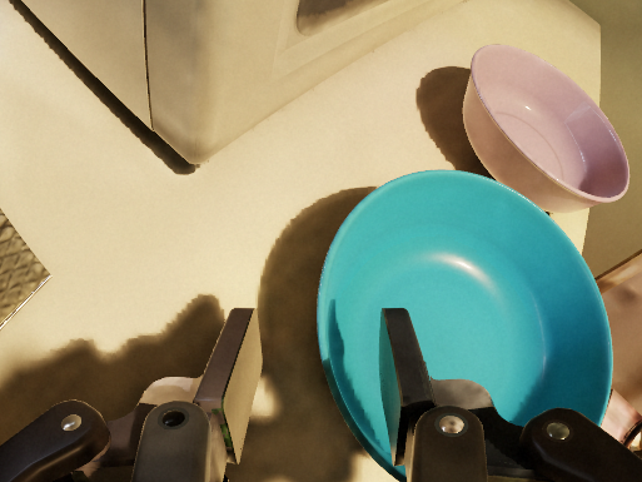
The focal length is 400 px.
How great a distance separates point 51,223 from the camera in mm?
137

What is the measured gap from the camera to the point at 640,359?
2.817ft

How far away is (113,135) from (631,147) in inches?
30.55

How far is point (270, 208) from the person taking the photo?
0.542ft

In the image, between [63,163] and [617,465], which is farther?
[63,163]

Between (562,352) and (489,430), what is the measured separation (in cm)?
10.4

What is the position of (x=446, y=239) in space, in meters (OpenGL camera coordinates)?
(0.053, 0.000, -0.166)

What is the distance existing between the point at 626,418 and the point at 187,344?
0.47 metres

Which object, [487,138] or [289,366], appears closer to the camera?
[289,366]

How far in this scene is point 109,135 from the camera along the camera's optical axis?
0.529 feet

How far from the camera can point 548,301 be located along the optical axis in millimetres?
153

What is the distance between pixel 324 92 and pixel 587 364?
0.600ft

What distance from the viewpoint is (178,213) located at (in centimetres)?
15.4

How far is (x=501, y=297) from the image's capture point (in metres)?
0.17

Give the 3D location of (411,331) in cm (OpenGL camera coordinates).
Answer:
(2.1, -2.1, -9.2)

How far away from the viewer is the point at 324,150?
187mm

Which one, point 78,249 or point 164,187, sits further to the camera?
point 164,187

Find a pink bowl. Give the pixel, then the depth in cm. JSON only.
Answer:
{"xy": [524, 132], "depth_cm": 23.1}
